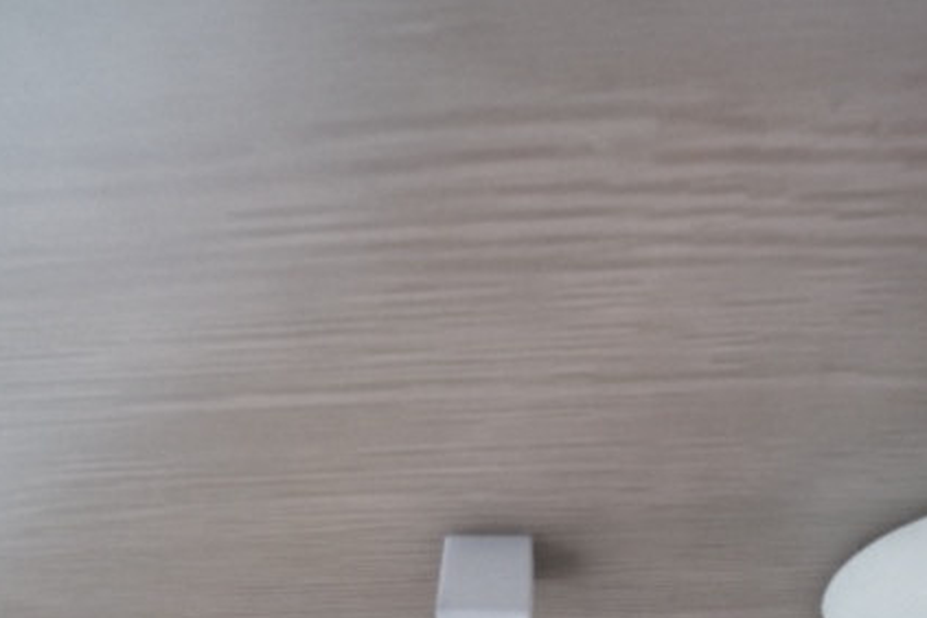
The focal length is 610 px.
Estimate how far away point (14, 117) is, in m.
0.085
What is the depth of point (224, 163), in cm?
8.9
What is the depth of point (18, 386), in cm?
11.5
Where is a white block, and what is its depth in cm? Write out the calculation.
Position in the image: (498, 614)
Edges: (438, 597), (531, 597)
Apparent size = 531 − 438 = 93 px
Real size ≈ 2.0 cm
Distance from the camera = focal length × real size ÷ apparent size = 610 × 2.0 ÷ 93 = 13.1 cm
